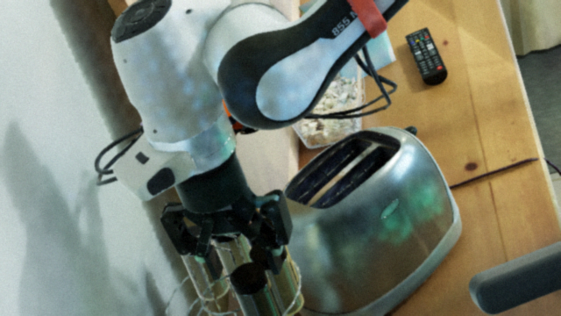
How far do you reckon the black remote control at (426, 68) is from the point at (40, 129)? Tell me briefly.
0.93 m or so.
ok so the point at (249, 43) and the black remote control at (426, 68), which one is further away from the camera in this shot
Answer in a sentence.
The black remote control at (426, 68), it's more distant.
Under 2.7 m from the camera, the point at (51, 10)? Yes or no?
Yes
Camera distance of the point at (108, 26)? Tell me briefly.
Approximately 1.59 m.
